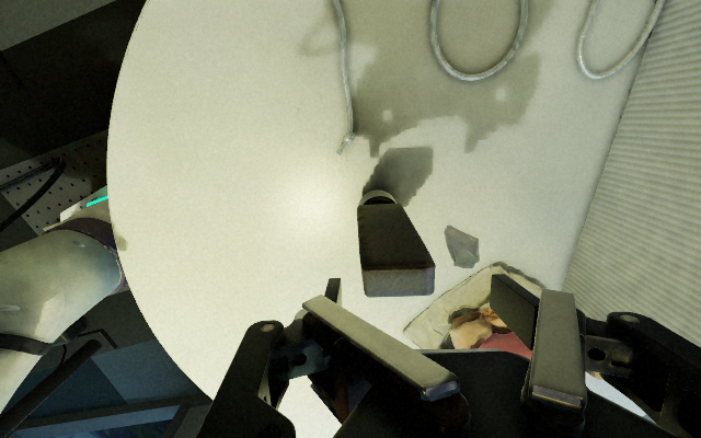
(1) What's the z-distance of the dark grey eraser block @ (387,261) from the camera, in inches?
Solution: Depth: 6.7 in.
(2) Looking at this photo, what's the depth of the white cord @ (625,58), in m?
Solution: Maybe 0.252 m.
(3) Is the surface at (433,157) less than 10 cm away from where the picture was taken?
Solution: no
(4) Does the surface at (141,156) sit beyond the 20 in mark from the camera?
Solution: no
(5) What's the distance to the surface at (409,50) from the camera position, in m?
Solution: I'd estimate 0.254 m.
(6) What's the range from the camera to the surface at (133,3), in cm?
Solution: Roughly 40.3 cm from the viewpoint.
